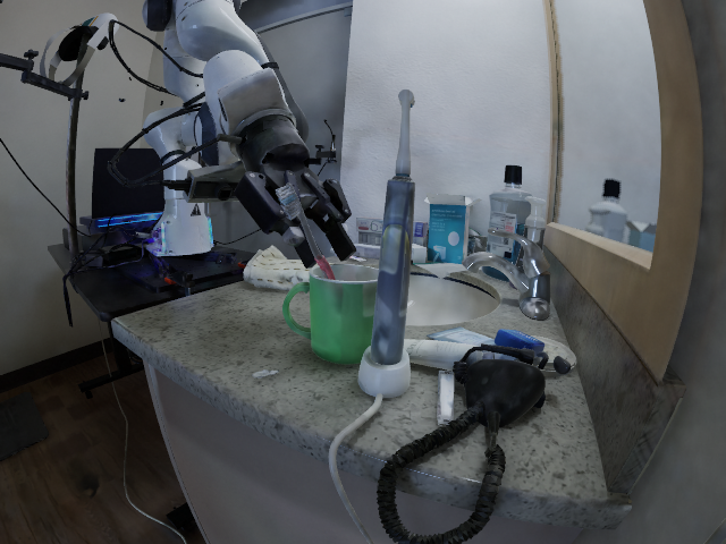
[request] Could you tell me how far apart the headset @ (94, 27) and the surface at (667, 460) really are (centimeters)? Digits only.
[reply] 124.8
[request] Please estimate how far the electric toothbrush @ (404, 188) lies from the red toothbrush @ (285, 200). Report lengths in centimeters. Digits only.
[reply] 9.1
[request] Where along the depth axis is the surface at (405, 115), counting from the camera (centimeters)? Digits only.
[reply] 23.9
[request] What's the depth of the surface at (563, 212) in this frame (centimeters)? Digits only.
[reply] 63.3
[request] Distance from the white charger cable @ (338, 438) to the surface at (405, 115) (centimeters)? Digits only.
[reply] 23.8
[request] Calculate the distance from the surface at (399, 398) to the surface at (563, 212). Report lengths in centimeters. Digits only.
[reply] 60.2
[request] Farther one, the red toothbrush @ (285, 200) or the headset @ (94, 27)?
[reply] headset
